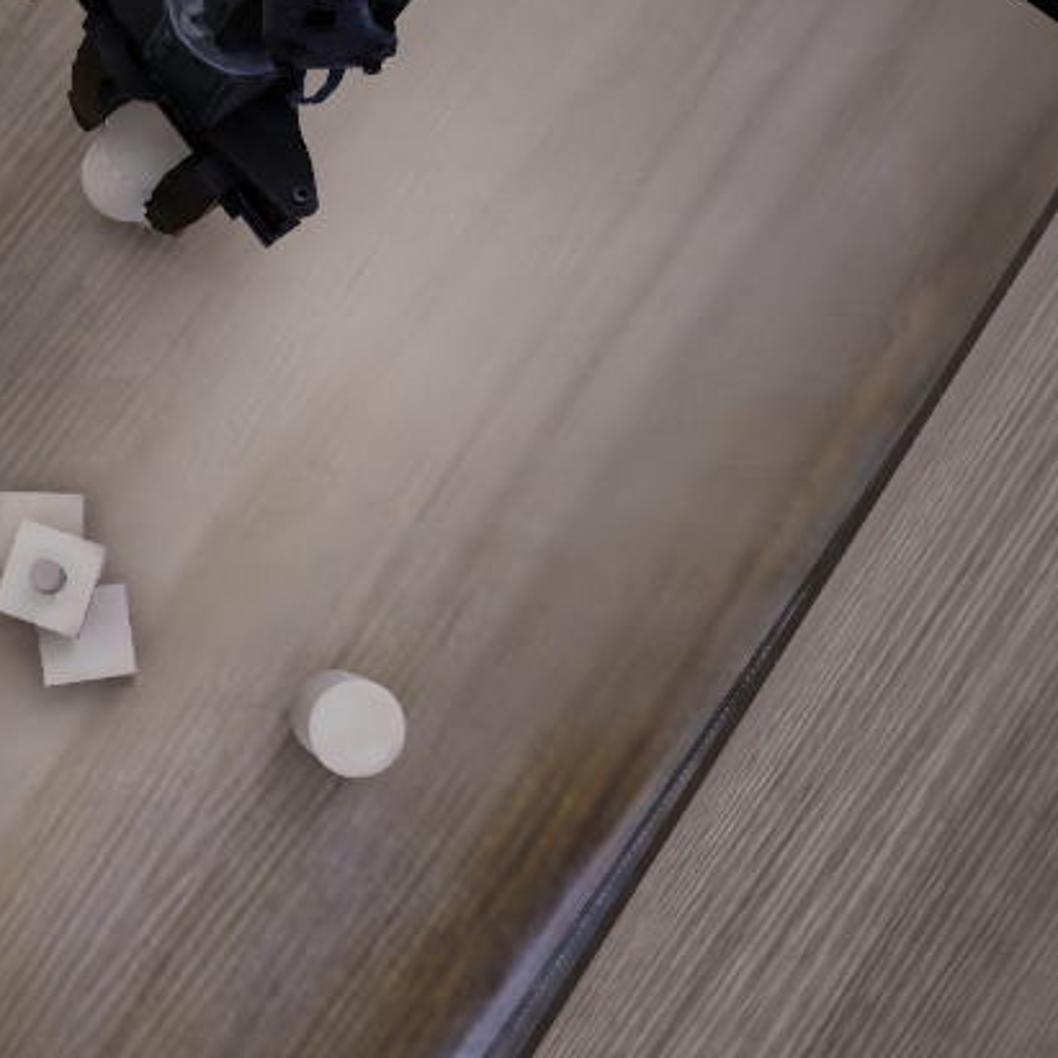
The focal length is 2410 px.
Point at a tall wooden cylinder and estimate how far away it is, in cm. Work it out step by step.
Location: (346, 737)
Endpoints: (314, 755), (382, 687)
Size in the image = √((382 − 314)² + (755 − 687)²) = 96 px
True size ≈ 2.9 cm
Depth = focal length × true size ÷ size in the image = 2410 × 2.9 ÷ 96 = 72.8 cm
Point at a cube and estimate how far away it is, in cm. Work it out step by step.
Location: (86, 570)
Endpoints: (34, 625), (65, 532)
Size in the image = √((65 − 34)² + (625 − 532)²) = 98 px
True size ≈ 3.0 cm
Depth = focal length × true size ÷ size in the image = 2410 × 3.0 ÷ 98 = 73.8 cm
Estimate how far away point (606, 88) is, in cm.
83.2
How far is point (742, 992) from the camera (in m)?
0.678
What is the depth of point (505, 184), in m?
0.828
